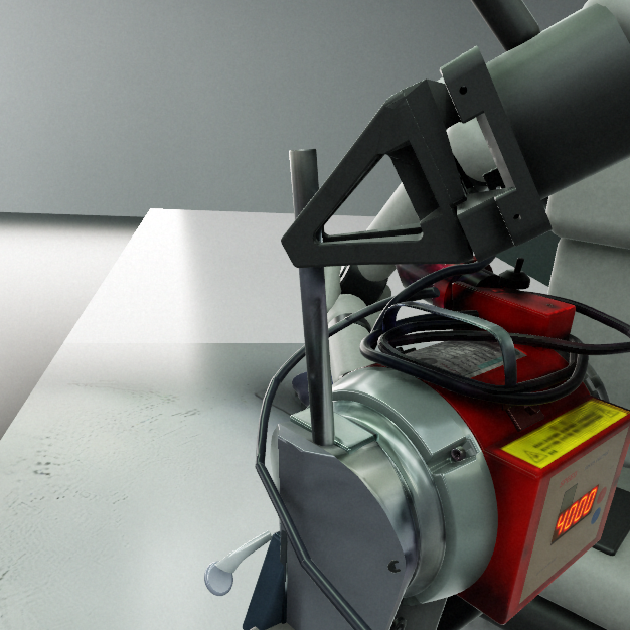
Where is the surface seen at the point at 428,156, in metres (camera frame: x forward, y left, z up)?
(0.235, -0.042, 0.057)

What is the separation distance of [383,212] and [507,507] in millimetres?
584

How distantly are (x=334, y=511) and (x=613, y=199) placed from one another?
0.560 m

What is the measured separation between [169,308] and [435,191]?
1.937m

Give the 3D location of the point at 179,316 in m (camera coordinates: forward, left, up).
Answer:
(2.025, 0.437, -0.012)

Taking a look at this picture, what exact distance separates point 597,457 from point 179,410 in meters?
1.158

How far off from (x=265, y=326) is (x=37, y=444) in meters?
0.875

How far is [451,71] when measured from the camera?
8.15 inches

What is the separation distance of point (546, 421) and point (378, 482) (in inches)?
4.78

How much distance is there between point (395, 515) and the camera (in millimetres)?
297

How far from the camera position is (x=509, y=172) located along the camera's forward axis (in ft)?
0.691

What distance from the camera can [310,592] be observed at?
324mm

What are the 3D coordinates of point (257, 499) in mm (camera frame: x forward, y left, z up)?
(1077, 103, -332)

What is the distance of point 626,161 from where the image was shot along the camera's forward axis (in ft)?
2.250

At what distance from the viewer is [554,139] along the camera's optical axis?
22.6 cm

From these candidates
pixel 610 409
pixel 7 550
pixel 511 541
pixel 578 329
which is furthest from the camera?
pixel 7 550

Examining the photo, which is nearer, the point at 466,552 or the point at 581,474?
the point at 466,552

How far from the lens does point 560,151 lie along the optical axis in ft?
0.751

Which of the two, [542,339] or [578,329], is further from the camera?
[578,329]

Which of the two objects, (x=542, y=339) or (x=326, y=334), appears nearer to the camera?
(x=326, y=334)

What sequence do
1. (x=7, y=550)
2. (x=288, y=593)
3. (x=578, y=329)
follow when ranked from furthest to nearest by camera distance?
(x=7, y=550) > (x=578, y=329) > (x=288, y=593)

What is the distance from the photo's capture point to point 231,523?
1007 mm

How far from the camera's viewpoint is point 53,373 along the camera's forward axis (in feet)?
5.087
